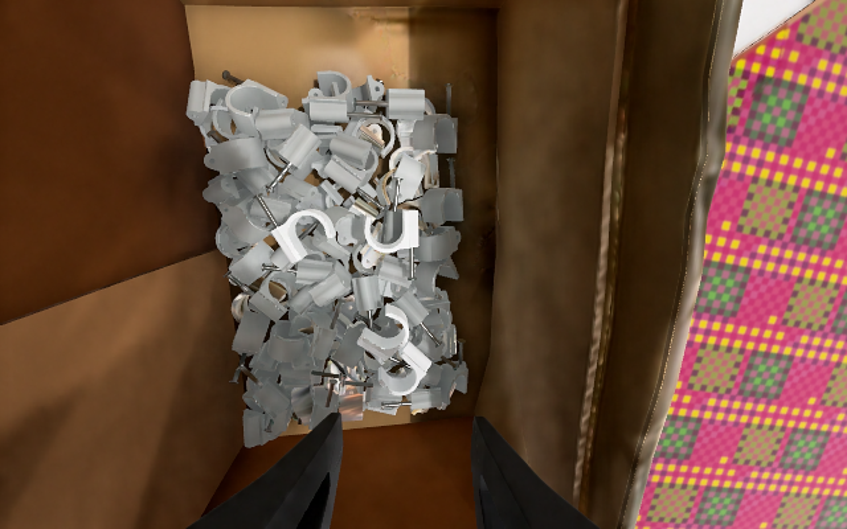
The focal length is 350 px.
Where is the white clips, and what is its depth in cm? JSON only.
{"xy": [298, 345], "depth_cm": 16.8}
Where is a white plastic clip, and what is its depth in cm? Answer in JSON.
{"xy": [409, 220], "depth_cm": 14.7}
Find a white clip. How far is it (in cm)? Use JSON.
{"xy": [416, 361], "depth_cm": 16.1}
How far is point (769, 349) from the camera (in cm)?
60.4
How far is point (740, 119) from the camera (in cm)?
51.3
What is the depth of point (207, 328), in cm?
15.8
